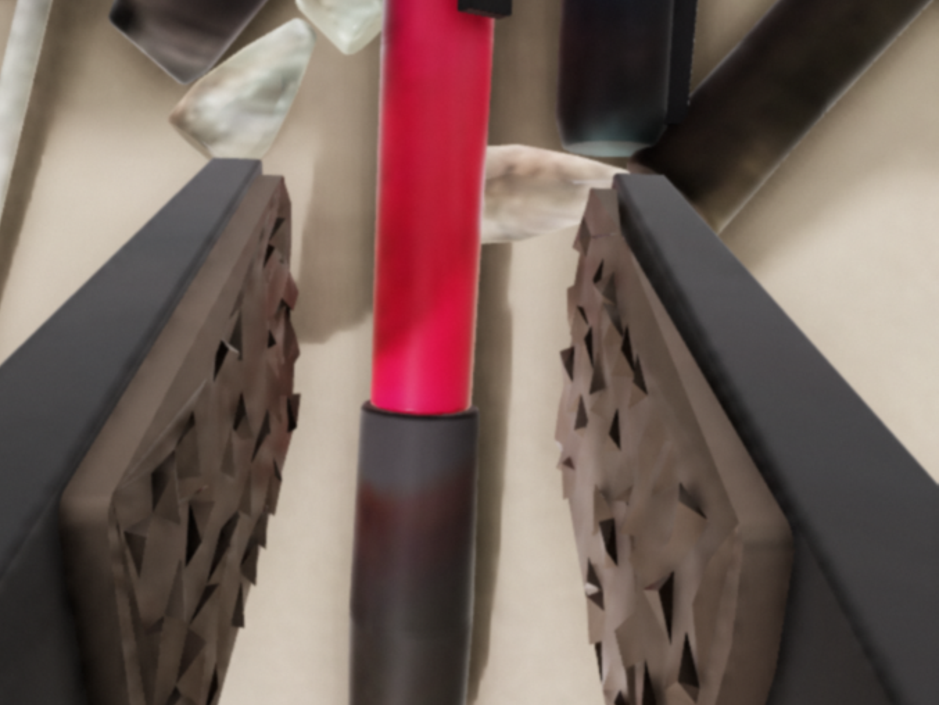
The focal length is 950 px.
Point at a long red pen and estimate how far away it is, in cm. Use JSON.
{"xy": [414, 117], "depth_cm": 8.2}
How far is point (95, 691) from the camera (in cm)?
4.1
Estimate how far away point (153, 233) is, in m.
0.061
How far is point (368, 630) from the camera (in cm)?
8.7
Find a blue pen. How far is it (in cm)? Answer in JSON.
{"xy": [630, 95], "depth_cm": 8.6}
